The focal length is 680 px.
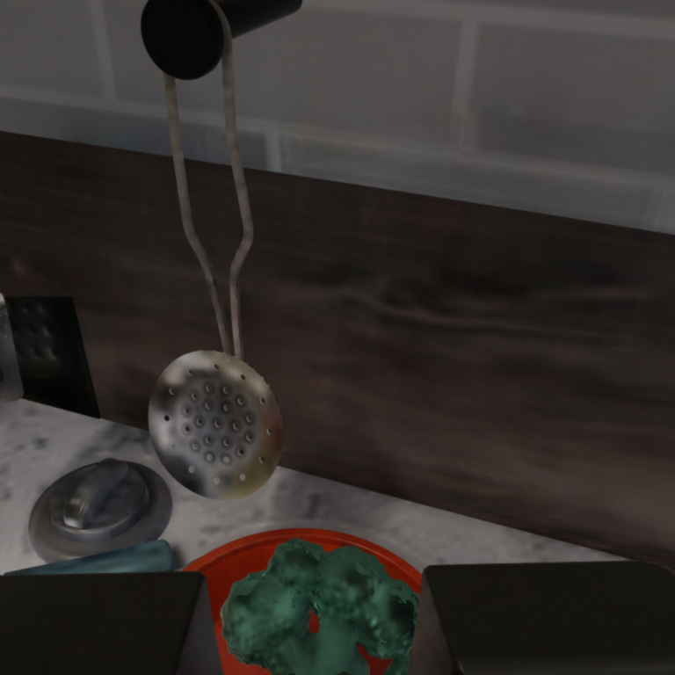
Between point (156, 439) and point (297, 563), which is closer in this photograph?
point (297, 563)

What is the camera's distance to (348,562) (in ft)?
0.539

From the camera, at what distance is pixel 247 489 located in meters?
0.202

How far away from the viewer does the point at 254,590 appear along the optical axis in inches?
6.36

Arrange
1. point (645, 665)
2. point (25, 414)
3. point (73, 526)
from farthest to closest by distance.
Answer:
point (25, 414), point (73, 526), point (645, 665)

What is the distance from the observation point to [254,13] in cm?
16.2

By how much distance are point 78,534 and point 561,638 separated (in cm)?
24.1

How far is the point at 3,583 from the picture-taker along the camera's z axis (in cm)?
4.9

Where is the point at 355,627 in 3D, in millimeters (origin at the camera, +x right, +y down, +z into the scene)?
(4, 68, 160)

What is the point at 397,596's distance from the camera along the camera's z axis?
0.527ft

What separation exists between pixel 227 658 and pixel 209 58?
6.46 inches

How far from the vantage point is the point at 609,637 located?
0.144ft

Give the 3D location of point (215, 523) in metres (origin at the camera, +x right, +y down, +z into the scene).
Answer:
(-0.048, 0.074, 0.271)

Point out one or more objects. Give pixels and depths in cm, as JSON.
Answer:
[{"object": "stove knob", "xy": [119, 489], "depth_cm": 26.8}, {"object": "skimmer", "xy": [229, 482], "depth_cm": 20.5}]

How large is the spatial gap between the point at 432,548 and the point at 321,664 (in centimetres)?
11.9

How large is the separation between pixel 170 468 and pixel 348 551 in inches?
2.76

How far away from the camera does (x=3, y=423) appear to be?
31.5 centimetres
